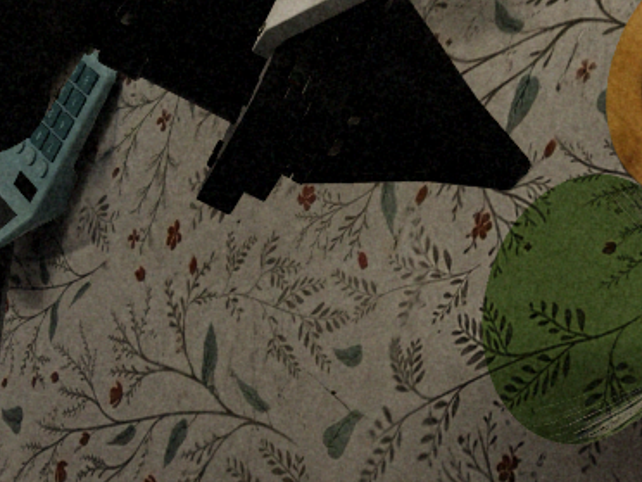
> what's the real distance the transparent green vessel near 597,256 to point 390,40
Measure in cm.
Taking depth into account, the transparent green vessel near 597,256 and point 390,40 are 12.3 centimeters apart.
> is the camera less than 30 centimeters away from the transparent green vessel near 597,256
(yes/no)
no
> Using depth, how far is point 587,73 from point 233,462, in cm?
The straight-line distance between point 587,73 and point 233,462 is 29.8 centimeters.
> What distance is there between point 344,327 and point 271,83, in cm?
The real-world distance between point 344,327 and point 271,83 is approximately 29.6 centimeters.
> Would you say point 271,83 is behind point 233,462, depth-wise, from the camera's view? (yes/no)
no
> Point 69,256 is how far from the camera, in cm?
From where the picture was taken, point 69,256 is about 98.9 centimeters away.
